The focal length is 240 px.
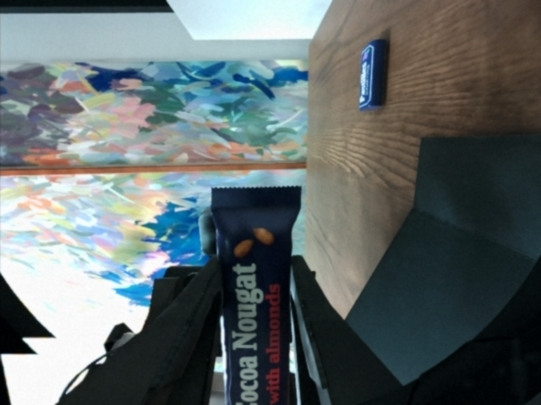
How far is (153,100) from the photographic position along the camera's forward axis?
0.831 m

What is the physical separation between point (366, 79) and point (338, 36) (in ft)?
0.805

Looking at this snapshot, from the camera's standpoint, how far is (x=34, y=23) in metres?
0.762

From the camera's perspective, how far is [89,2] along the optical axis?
71.8 cm

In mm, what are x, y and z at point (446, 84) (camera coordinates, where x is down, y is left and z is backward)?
(-103, -154, -211)

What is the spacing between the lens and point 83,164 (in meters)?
0.879

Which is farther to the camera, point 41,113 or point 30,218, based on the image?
point 30,218

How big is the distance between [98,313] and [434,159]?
1.319 m

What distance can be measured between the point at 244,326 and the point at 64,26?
1106mm

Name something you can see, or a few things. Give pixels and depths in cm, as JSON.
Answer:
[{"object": "small blue candy pack", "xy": [370, 65], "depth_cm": 31.2}]

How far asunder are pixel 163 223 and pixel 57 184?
1.308 ft

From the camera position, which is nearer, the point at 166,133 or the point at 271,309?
the point at 271,309

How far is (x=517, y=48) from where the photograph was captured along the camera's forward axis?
153mm

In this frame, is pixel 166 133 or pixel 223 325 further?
pixel 166 133

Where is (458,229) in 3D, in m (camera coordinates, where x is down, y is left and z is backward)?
(0.023, -0.155, -0.199)

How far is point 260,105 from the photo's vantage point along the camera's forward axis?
84.8 cm

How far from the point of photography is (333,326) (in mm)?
65

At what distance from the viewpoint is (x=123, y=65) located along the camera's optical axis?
800 millimetres
